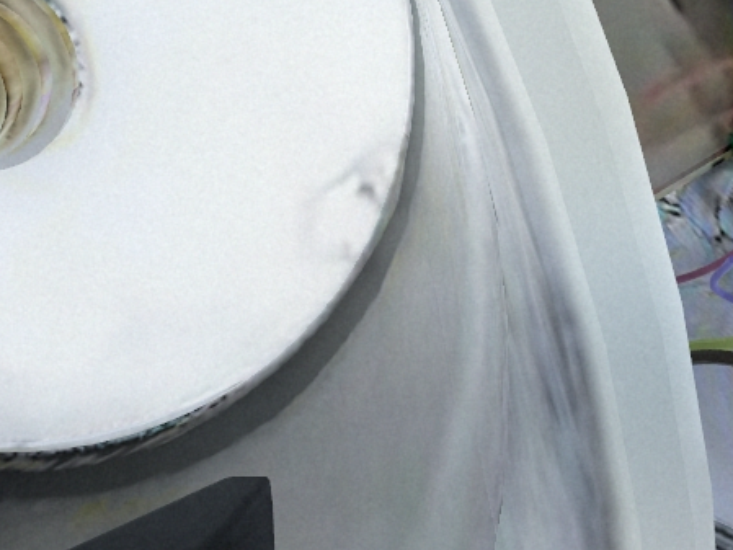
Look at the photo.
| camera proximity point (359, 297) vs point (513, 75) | point (513, 75) |
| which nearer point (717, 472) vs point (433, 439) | point (433, 439) |
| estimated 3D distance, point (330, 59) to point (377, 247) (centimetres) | 3.3 |
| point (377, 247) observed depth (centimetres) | 19.9 |
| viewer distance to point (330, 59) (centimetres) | 19.8 |
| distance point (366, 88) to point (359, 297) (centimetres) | 3.6 |
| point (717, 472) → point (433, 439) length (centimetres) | 35.5 |
